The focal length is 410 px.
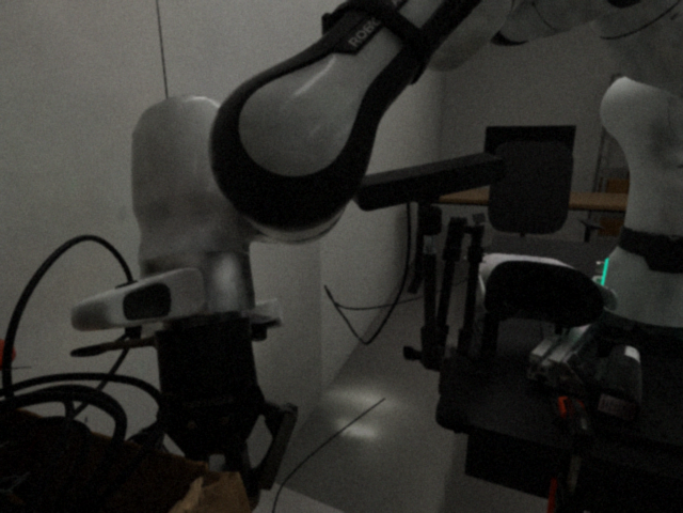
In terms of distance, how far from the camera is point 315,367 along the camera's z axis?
68.12 inches

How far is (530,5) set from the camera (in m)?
0.44

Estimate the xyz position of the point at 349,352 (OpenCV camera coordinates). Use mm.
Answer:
(43, 515, 2193)

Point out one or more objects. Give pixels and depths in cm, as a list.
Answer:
- virtual reality headset [530,296]: 66.0 cm

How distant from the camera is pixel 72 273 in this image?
0.66 meters

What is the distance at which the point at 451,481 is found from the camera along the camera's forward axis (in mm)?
1384

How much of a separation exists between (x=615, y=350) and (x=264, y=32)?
1.11 metres

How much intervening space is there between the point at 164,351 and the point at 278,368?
1.13 meters

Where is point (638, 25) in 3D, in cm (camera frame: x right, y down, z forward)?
(35.7, -27.7, 48.9)

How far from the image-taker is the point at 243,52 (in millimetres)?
1043

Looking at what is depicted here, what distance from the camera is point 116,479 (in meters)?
0.20

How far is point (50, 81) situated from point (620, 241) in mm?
926

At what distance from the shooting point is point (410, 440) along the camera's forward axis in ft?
5.16

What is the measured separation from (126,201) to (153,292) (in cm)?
55.2

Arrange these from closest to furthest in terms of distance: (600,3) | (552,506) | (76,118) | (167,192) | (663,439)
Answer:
(167,192) → (600,3) → (663,439) → (552,506) → (76,118)

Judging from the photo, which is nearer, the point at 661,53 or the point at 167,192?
the point at 167,192

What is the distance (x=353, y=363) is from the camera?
83.21 inches

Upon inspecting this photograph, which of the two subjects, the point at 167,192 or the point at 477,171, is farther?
the point at 477,171
